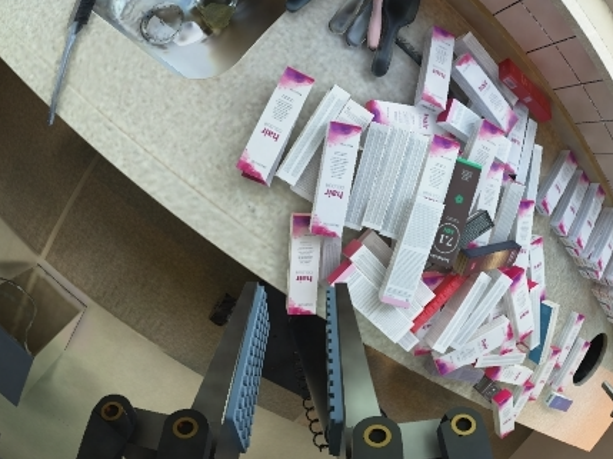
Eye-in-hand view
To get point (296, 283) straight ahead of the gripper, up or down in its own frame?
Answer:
Down.
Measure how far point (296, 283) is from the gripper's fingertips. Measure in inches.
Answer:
16.0 inches.
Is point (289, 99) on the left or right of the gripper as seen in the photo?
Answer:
Left.
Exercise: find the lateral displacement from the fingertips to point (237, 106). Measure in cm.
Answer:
Left 11.8 centimeters.
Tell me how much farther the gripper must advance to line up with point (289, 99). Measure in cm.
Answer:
38.1 centimeters.
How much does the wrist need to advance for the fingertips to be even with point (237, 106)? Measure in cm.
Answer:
42.2 centimeters.
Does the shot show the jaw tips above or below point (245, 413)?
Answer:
Above.
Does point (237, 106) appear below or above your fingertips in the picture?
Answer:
Above.
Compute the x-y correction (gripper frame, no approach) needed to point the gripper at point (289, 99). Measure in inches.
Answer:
Left 1.3 inches, up 2.1 inches.
